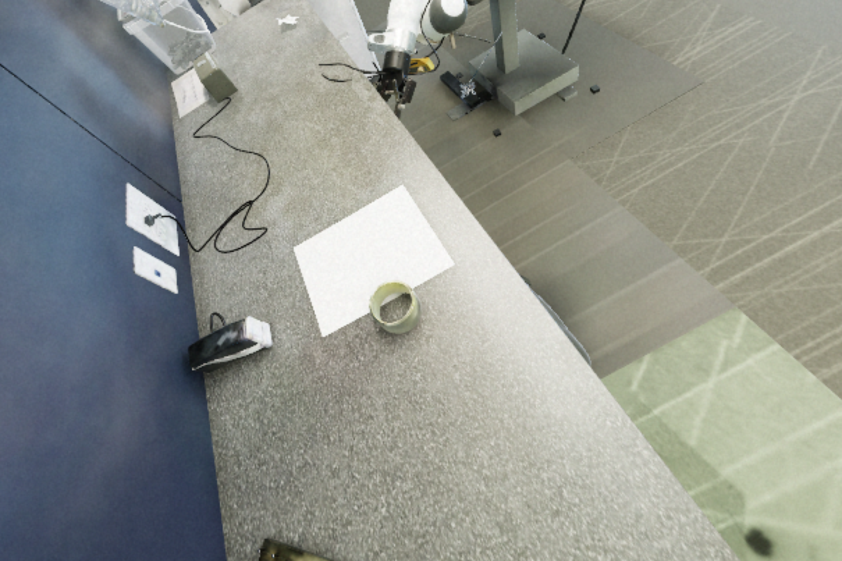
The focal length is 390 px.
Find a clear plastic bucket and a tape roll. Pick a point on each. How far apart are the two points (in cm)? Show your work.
Clear plastic bucket: at (185, 43), depth ≈ 145.6 cm
Tape roll: at (412, 319), depth ≈ 66.2 cm
Gap across the image ≈ 114.2 cm
Depth gap = 145.6 − 66.2 = 79.4 cm
Distance = √(gap across the image² + depth gap²) = √(114.2² + 79.4²) = 139.1 cm
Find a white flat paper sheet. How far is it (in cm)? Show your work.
Pixel: (361, 240)
Edges: (309, 292), (428, 224)
Size in pixels = √((428 − 309)² + (292 − 224)²) = 137 px
True size ≈ 28.0 cm
Depth = focal length × true size ÷ size in pixels = 390 × 28.0 ÷ 137 = 79.7 cm
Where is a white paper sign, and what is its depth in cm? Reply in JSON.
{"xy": [195, 93], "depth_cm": 139.6}
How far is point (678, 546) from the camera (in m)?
0.447
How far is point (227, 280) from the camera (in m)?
0.893
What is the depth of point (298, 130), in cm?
108.4
